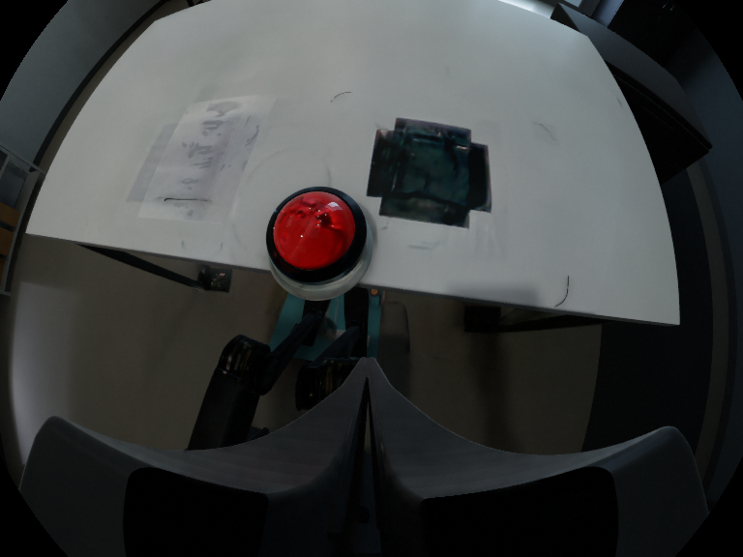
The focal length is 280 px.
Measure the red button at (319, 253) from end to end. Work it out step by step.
Physical span ≈ 11.5 cm
Endpoints: (319, 186), (319, 300)
Span in the image = 300 − 186 = 114 px
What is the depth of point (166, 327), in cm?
101.3
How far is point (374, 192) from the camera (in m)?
0.317
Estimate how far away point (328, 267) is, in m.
0.256
